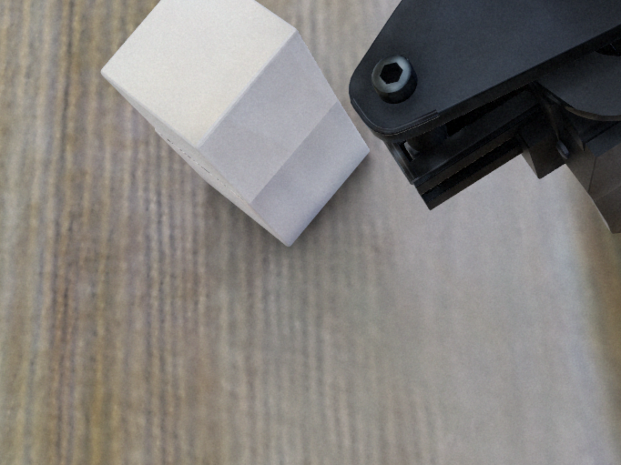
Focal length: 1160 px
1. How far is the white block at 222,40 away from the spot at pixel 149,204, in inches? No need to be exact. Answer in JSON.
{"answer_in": 3}
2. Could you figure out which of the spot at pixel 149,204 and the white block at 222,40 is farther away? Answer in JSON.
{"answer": "spot at pixel 149,204"}
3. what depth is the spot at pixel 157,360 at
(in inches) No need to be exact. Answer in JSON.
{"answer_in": 11}
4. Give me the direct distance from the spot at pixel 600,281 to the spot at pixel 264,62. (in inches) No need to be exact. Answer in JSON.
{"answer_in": 3}
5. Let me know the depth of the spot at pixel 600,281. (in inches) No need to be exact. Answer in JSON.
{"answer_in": 10}
